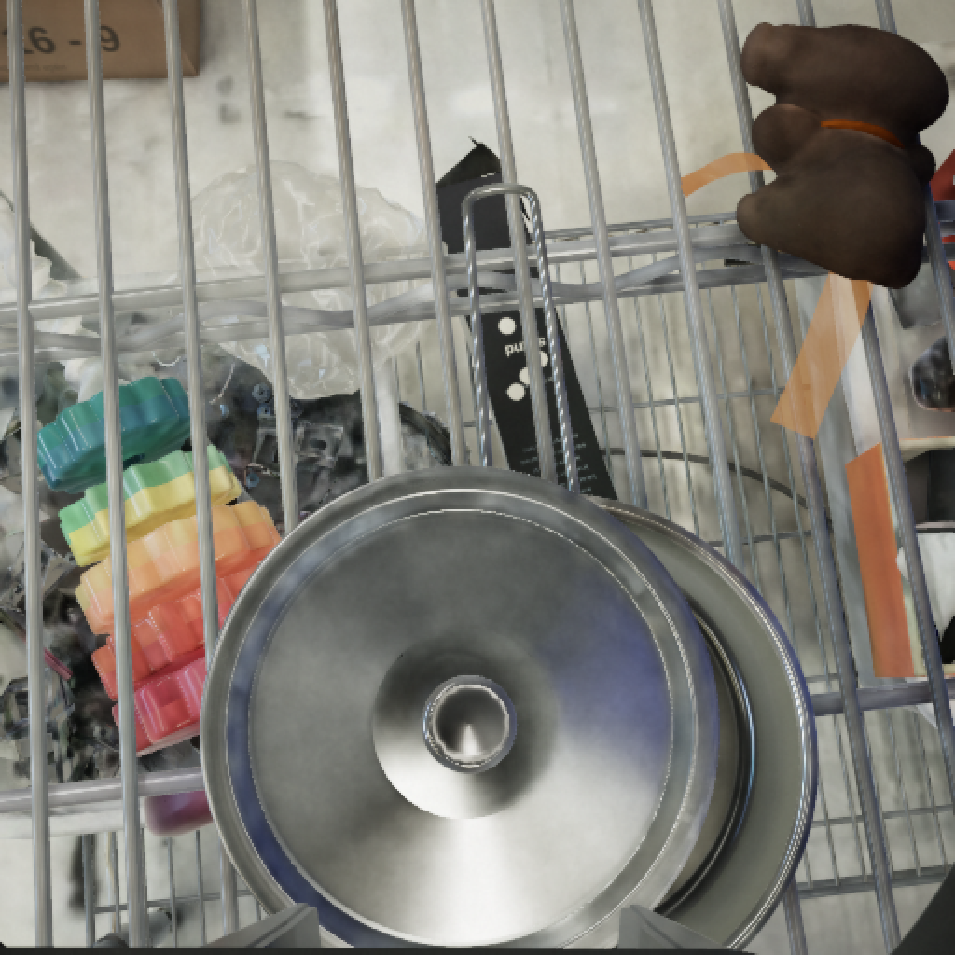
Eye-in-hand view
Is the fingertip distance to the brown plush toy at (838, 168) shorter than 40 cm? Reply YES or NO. YES
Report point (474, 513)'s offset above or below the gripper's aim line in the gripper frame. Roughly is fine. up: 2 cm
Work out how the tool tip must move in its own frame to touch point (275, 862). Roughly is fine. left: 4 cm, down: 3 cm, forward: 4 cm
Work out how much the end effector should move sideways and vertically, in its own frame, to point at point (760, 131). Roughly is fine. right: 6 cm, up: 8 cm
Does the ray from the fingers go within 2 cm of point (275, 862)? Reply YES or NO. NO
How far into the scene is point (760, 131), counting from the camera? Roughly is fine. 25 cm
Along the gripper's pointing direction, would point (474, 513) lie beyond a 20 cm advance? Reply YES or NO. NO
